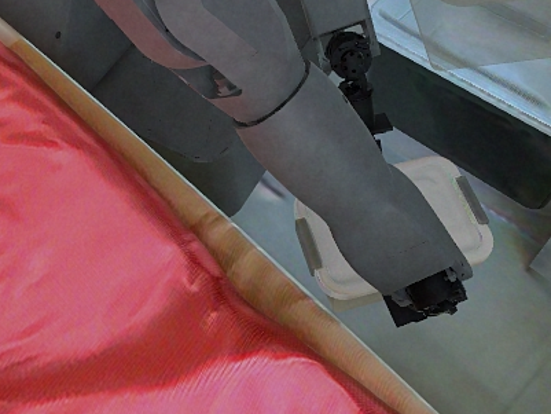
**Estimate the camera's range to the small white lidded box at pixel (301, 223). No need to be exact. Don't use digits.**
Ninety-nine centimetres

**How far away does the spot at (300, 63) sit from the point where this was shot? No need to be exact. Don't use digits.**
Fifty-seven centimetres

**Find the distance between the spot at (58, 373) and the camera. No need to be exact. Don't use digits.**
Fifty-four centimetres

**In the actual world, the small white lidded box at pixel (301, 223) is how far from the spot at (58, 373)? No need to be exact. Don't use digits.**
Fifty-three centimetres

**how far between the spot at (379, 76) and the spot at (85, 384)
No need to be exact. Don't use digits.**
Eighty-three centimetres

**For this image, determine the depth of the spot at (379, 76). No need to be exact. Don't use digits.**
One hundred sixteen centimetres

